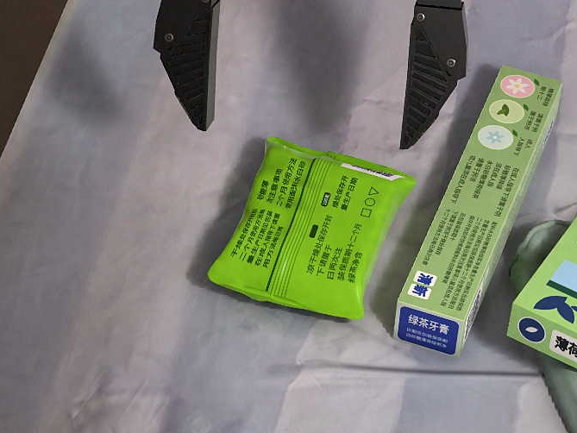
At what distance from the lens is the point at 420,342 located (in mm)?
1078

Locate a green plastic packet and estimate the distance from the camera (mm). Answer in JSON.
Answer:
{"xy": [348, 208], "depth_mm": 1112}

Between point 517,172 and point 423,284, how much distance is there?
99 millimetres

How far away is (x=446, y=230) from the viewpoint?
3.598 ft

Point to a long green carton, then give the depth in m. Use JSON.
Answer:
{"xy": [442, 320], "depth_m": 1.060}

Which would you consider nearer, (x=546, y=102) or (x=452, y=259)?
(x=452, y=259)

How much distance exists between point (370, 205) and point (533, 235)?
89mm

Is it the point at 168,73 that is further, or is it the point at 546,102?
the point at 546,102

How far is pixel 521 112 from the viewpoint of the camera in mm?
1160

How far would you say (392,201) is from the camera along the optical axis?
3.689 ft

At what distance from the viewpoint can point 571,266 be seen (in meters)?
1.046

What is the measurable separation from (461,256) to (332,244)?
68mm

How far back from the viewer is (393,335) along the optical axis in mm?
1083

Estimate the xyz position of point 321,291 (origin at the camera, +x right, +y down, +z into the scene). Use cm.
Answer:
(1.7, 3.9, 108.0)

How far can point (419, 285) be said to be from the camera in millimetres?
1070

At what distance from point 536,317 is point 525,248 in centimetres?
8.0

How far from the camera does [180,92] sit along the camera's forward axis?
3.488ft

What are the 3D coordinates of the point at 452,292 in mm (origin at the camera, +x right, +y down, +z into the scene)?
(84, 39, 1067)
